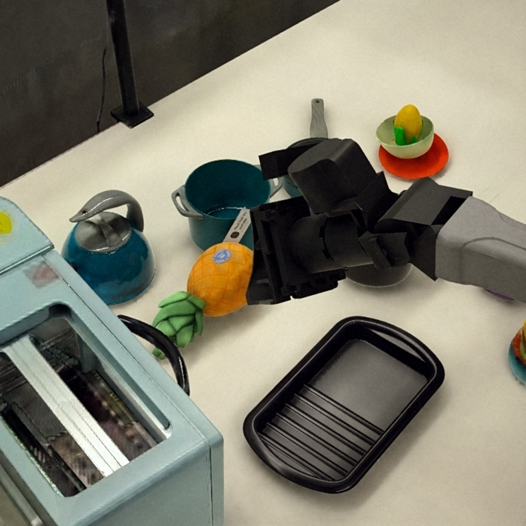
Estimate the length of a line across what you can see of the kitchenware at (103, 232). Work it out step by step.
Actual size ≈ 7.2 cm
Opposite edges: (74, 232), (131, 232)
Apparent size = 131 - 74 = 57 px
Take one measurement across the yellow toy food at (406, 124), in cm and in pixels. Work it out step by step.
Actual size ≈ 4.3 cm
Opposite edges: (393, 124), (423, 124)
Apparent size = 423 - 393 = 30 px
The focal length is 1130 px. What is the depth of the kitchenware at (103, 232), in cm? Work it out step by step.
Distance = focal length × actual size / apparent size = 1130 × 7.2 / 57 = 142.7 cm
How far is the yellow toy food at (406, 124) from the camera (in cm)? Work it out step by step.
Distance = focal length × actual size / apparent size = 1130 × 4.3 / 30 = 162.0 cm
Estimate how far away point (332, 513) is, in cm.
126.7
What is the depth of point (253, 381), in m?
1.388
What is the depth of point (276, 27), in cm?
272.8
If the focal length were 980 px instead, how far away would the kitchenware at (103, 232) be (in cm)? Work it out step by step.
Distance = focal length × actual size / apparent size = 980 × 7.2 / 57 = 123.8 cm
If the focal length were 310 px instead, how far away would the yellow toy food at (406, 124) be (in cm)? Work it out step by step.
Distance = focal length × actual size / apparent size = 310 × 4.3 / 30 = 44.4 cm
